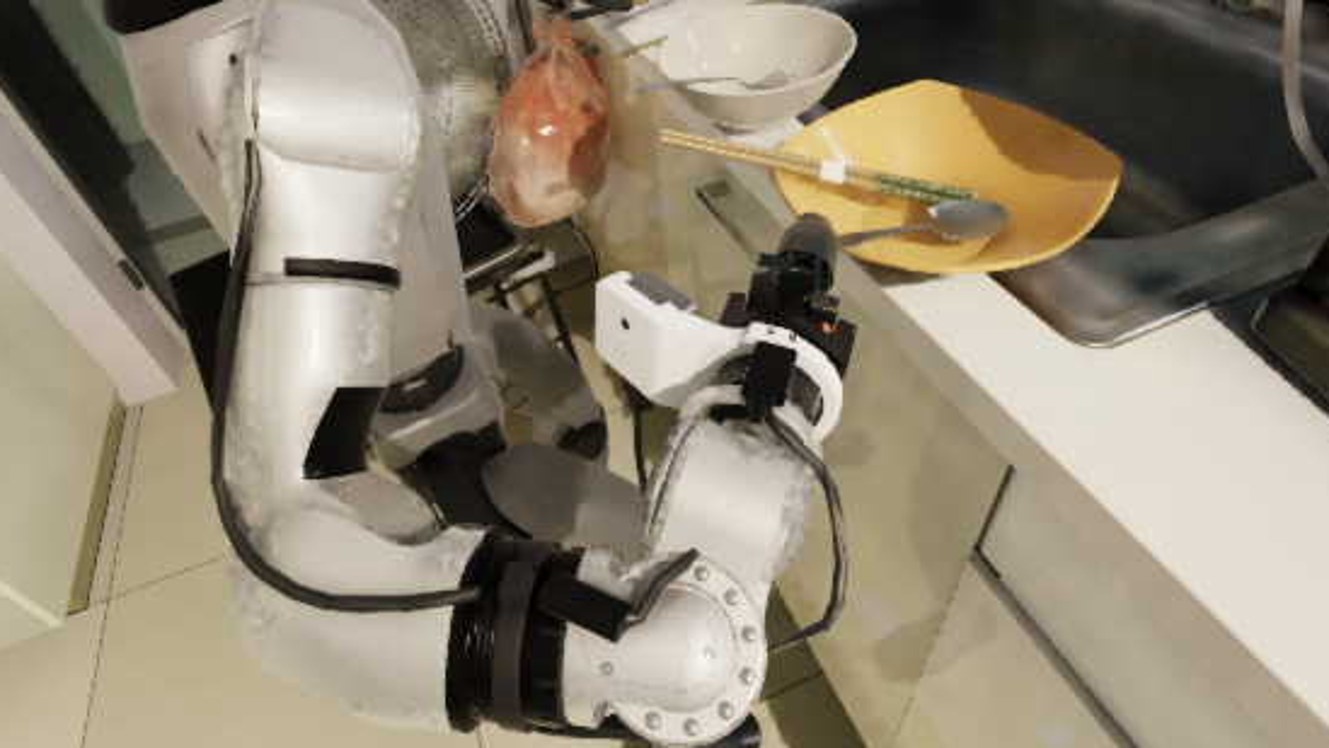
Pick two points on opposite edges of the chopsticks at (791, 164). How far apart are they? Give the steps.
Real size ≈ 21.3 cm
Edge pixels: (661, 137), (955, 198)
Size in pixels = √((955 − 661)² + (198 − 137)²) = 300 px
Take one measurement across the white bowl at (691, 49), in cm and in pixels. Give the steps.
Real size ≈ 16.0 cm
Edge pixels: (658, 66), (844, 66)
Size in pixels = 844 − 658 = 186 px
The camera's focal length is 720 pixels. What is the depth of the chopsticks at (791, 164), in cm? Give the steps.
Distance from the camera = focal length × real size / size in pixels = 720 × 21.3 / 300 = 51.1 cm
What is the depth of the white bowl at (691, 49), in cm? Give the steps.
Distance from the camera = focal length × real size / size in pixels = 720 × 16.0 / 186 = 61.9 cm
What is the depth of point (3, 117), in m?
1.357
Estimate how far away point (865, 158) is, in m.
0.546
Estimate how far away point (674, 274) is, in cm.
105.7
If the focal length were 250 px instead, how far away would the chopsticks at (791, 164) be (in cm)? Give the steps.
Distance from the camera = focal length × real size / size in pixels = 250 × 21.3 / 300 = 17.8 cm
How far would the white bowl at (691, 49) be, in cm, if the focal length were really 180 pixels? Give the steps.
Distance from the camera = focal length × real size / size in pixels = 180 × 16.0 / 186 = 15.5 cm
